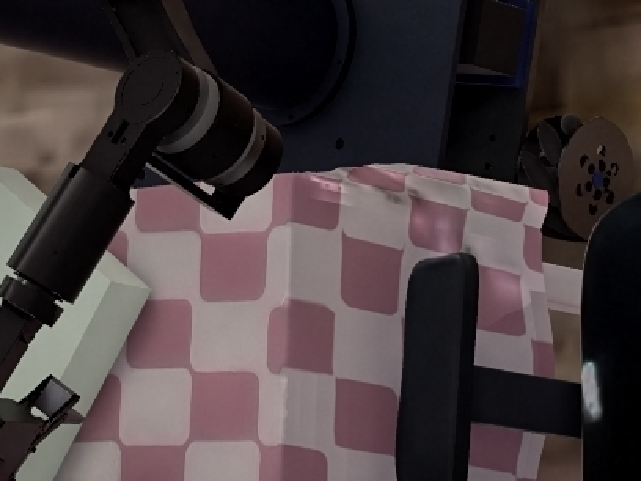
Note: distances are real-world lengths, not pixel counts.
The Euclidean distance from pixel x=231, y=25 to pixel x=456, y=362 measures 66cm.
Pixel x=118, y=0 lies at roughly 325cm from the camera.
The difference in camera distance, pixel x=277, y=47 minus pixel x=456, y=362, is 57cm.
Measured in 3D, the distance from pixel x=619, y=19 to pixel x=47, y=451 is 98cm.
From the camera's viewpoint, the farther of pixel x=619, y=19 and pixel x=602, y=261 is pixel x=619, y=19.
The z-distance from the camera to pixel x=231, y=25 is 388cm.
